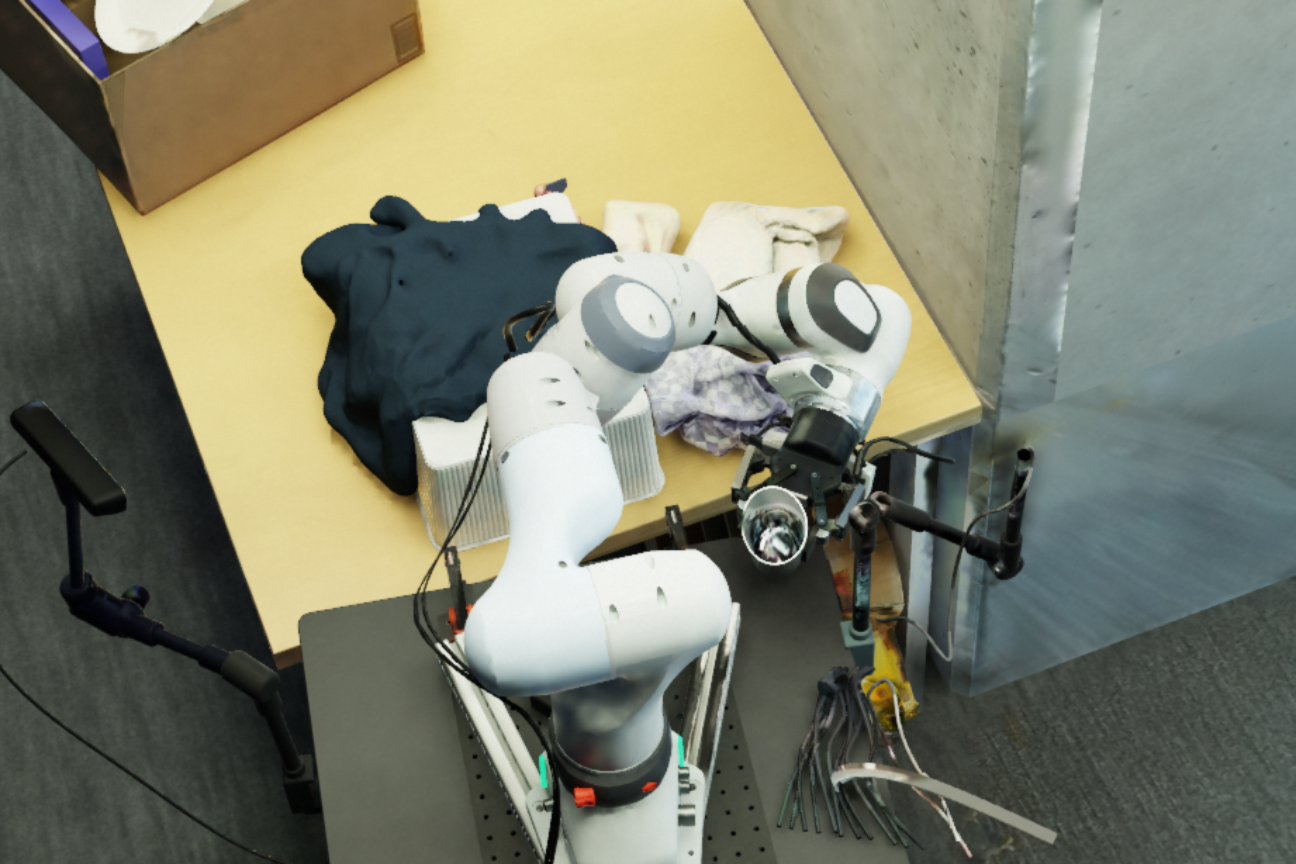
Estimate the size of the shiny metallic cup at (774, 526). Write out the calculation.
Physical span: about 9.9 cm
Edge pixels: (774, 486), (774, 576)
Span in the image = 576 - 486 = 90 px
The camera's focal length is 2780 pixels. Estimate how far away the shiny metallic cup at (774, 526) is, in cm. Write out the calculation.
Depth = focal length * physical span / span in the image = 2780 * 9.9 / 90 = 305.8 cm
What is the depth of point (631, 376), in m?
2.807
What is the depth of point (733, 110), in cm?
371.6
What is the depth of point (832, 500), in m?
3.732
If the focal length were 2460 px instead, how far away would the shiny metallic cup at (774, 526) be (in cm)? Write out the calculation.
Depth = focal length * physical span / span in the image = 2460 * 9.9 / 90 = 270.6 cm
